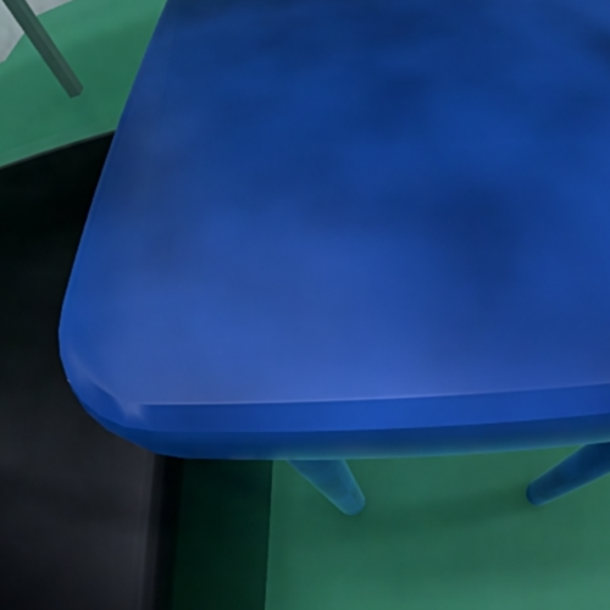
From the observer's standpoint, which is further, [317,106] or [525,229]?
[317,106]

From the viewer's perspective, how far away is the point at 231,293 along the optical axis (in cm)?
12.5

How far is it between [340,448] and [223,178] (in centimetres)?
8.4

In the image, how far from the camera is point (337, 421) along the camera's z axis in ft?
0.346

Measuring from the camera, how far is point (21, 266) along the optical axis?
13.78 inches

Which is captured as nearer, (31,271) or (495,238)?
(495,238)

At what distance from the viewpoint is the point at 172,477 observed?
25.6 centimetres

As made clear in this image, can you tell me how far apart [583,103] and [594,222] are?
4.9cm

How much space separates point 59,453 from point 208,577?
122 millimetres

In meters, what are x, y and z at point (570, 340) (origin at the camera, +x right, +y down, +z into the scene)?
(0.060, 0.007, 0.102)

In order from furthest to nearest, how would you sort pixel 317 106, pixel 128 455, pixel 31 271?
pixel 31 271 → pixel 128 455 → pixel 317 106

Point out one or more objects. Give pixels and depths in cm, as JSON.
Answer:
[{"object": "stool", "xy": [454, 193], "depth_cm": 12.7}]

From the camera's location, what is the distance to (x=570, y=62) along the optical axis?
0.145 metres

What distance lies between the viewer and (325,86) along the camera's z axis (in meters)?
0.158

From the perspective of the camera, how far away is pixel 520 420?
0.099m

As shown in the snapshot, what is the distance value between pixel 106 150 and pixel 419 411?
15.13 inches

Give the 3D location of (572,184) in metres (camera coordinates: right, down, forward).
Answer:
(0.073, -0.033, 0.122)

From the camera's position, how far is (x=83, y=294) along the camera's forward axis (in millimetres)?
135
